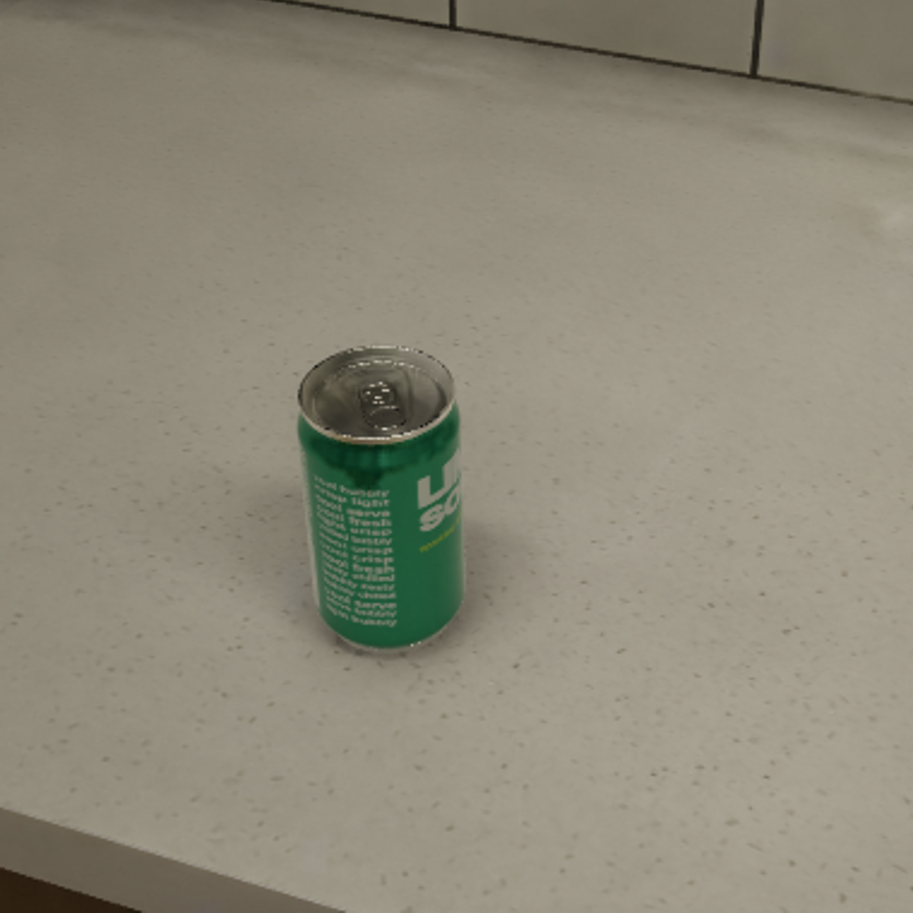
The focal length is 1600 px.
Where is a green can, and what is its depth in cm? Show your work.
Position in the image: (376, 436)
Endpoints: (375, 346), (386, 653)
Apparent size = sqrt((386 - 375)^2 + (653 - 346)^2) = 307 px
Physical size ≈ 11.3 cm
Depth = focal length * physical size / apparent size = 1600 * 11.3 / 307 = 58.9 cm
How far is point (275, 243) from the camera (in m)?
0.827
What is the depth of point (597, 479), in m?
0.681
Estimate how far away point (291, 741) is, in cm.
56.1
